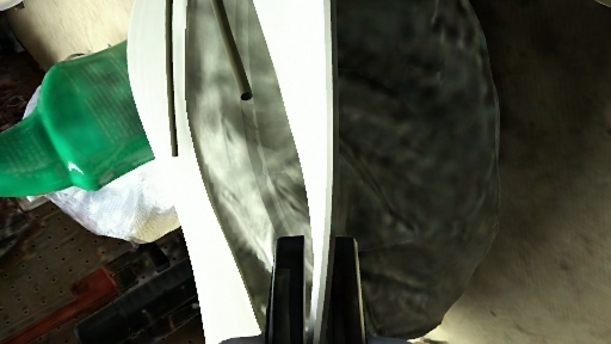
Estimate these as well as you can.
distance camera to the spot at [251, 129]: 0.349 m
distance camera to the spot at [593, 260]: 0.275 m
distance camera to the spot at [414, 85]: 0.229 m
distance camera to the spot at [400, 98]: 0.230 m
distance camera to the spot at [258, 213]: 0.342 m
distance camera to the spot at [480, 108]: 0.232 m
